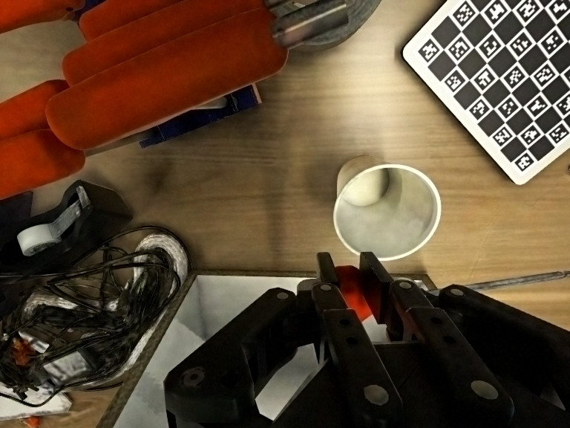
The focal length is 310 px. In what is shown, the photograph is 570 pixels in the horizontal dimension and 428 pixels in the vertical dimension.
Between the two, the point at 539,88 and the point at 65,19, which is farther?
the point at 539,88

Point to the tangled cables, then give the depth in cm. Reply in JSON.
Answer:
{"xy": [151, 280], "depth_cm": 40.7}

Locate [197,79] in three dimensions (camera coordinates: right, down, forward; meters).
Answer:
(-0.029, -0.044, 0.101)

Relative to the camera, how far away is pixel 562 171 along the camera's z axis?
34.7 cm

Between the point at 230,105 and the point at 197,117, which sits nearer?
the point at 230,105

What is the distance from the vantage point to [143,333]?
0.459 metres

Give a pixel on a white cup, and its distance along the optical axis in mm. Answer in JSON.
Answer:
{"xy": [384, 198], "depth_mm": 353}

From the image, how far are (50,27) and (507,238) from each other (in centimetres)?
56.6

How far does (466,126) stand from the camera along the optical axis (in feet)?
1.039

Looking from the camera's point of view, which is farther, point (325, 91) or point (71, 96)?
point (325, 91)

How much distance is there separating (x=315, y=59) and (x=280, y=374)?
0.424 m

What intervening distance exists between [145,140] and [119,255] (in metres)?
0.209

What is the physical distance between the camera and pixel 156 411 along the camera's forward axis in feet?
0.939

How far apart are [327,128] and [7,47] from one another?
1.150 feet

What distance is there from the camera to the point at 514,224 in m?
0.372

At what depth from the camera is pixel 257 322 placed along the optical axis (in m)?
0.105

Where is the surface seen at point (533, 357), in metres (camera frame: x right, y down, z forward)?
(0.088, 0.050, 0.108)

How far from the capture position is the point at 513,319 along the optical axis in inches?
4.10

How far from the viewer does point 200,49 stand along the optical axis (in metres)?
0.099
